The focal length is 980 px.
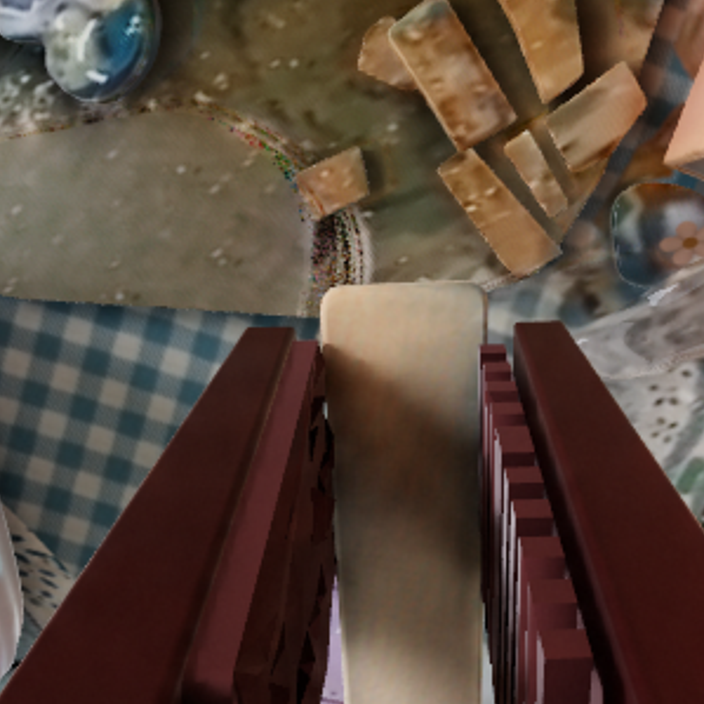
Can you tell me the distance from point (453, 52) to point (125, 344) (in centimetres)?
13.2

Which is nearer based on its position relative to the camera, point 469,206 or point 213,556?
point 213,556

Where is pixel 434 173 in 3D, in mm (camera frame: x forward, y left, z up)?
(296, -25, 52)

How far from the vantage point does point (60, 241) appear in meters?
0.306

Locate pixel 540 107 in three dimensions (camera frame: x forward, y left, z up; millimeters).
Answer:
(292, -56, 71)

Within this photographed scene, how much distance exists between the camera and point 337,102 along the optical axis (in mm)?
296

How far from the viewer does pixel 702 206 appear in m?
0.292

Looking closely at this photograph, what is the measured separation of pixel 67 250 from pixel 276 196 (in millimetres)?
65

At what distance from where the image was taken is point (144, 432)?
1.039 ft

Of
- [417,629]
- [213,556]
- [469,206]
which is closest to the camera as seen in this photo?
[213,556]

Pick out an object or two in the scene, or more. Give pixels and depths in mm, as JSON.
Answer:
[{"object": "golden-brown angular chunk", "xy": [545, 45], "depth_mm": 284}, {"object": "flower charm", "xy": [641, 231], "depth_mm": 294}, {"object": "cream rectangular slab", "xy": [392, 516], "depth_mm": 79}]

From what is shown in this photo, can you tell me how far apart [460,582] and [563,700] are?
0.135ft

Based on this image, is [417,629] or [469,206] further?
[469,206]

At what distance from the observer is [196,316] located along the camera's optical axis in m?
0.312

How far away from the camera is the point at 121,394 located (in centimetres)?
31.6

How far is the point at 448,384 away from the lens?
0.078 metres

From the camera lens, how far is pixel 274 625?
4.5cm

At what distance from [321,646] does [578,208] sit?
0.806ft
